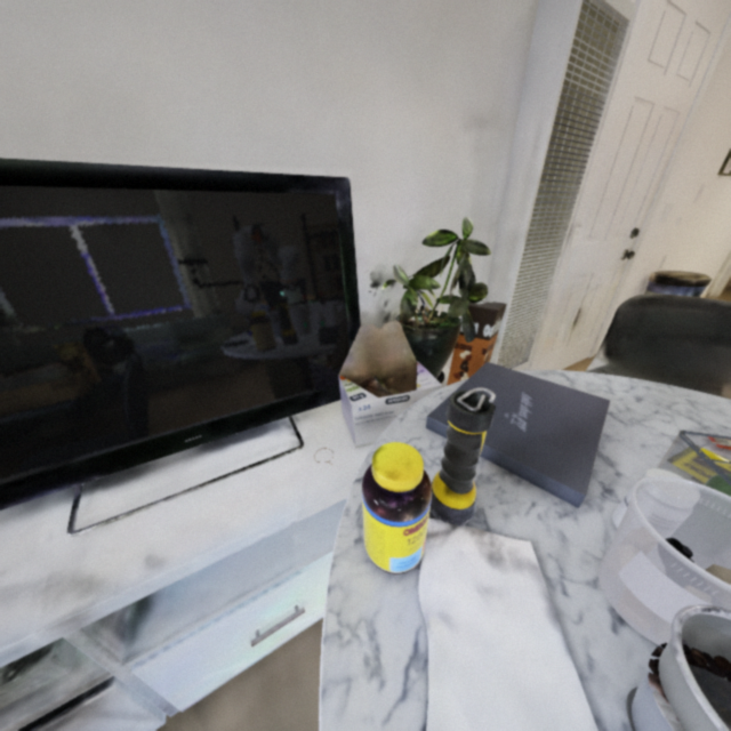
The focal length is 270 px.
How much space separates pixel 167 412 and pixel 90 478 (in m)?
0.20

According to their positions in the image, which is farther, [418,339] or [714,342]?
[714,342]

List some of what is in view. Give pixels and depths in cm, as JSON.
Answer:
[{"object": "yellow capped jar", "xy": [403, 540], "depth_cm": 29.4}, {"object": "plant", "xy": [440, 339], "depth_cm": 78.1}, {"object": "dark grey box", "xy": [543, 416], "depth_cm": 54.4}]

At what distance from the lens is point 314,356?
745mm

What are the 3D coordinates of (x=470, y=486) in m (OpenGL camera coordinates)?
(0.139, -0.160, -0.357)

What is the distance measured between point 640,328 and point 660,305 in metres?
0.12

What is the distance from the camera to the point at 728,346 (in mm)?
1085

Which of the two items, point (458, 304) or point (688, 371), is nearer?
point (458, 304)

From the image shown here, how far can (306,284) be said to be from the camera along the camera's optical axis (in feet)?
2.20

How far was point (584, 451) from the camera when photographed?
462 mm

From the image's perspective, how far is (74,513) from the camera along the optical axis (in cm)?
54.3

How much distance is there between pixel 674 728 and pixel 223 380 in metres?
0.76

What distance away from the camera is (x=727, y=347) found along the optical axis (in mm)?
1087

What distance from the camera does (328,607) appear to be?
30.8 centimetres

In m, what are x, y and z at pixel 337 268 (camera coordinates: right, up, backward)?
(-0.072, 0.250, -0.695)

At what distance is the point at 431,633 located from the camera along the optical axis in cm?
28.2

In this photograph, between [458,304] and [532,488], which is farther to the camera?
[458,304]

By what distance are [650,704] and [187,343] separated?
0.79 meters
